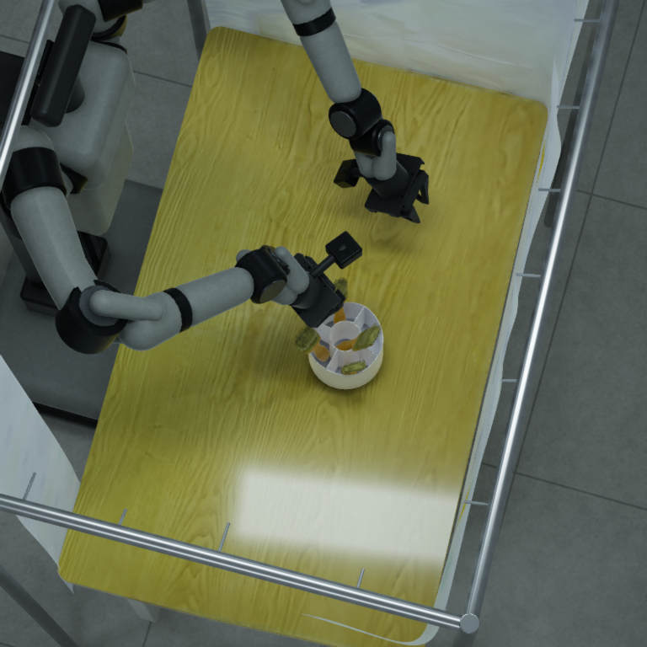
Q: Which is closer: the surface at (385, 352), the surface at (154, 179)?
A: That's the surface at (385, 352).
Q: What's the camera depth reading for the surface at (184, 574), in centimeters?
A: I'd say 362 cm.
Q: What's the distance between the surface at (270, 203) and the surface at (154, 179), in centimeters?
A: Roughly 84 cm.
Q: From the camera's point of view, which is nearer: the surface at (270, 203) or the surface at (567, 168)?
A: The surface at (567, 168) is nearer.
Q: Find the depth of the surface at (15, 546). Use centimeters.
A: Around 439 cm.
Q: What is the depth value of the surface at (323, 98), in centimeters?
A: I'd say 384 cm.
